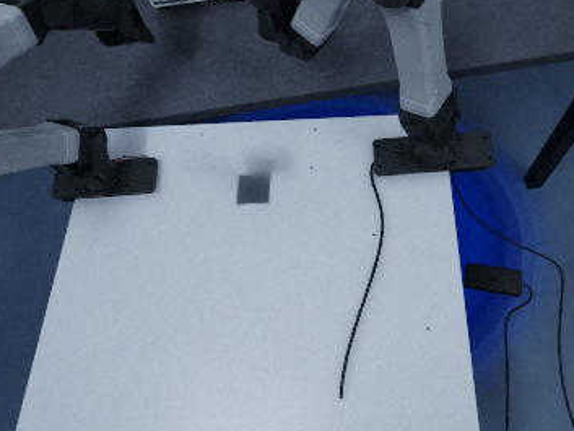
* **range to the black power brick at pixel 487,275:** 144.8 cm
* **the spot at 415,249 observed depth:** 77.7 cm
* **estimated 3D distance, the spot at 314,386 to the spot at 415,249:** 26.2 cm
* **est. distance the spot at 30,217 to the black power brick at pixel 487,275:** 161.5 cm
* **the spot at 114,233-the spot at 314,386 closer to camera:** the spot at 314,386
